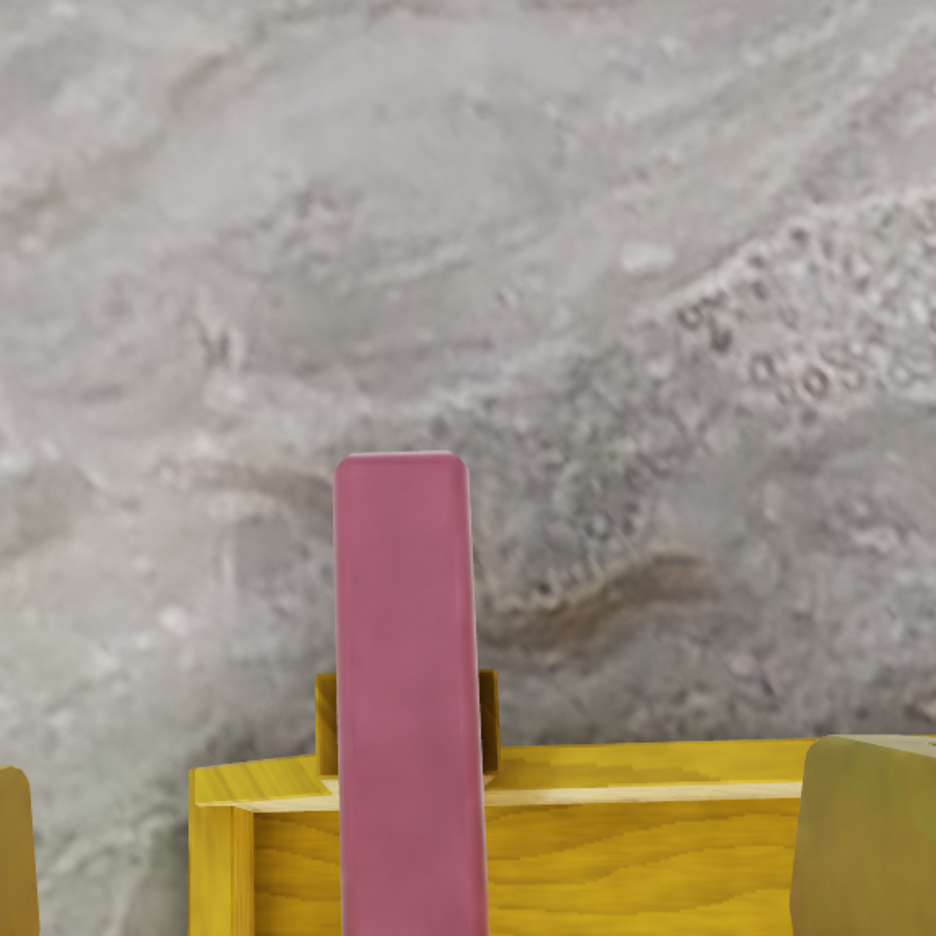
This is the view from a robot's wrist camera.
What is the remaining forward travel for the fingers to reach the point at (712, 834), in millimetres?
66
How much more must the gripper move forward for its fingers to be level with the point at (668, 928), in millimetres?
61
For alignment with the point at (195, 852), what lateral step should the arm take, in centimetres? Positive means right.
-2.1
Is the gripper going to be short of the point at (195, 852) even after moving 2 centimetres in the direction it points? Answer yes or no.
yes
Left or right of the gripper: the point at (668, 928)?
right
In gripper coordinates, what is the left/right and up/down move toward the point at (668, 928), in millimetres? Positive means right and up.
[32, -50]
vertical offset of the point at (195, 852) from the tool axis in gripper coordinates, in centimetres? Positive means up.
-3.1
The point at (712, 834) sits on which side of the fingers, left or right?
right
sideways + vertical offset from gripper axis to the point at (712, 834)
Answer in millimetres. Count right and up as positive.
[38, -40]
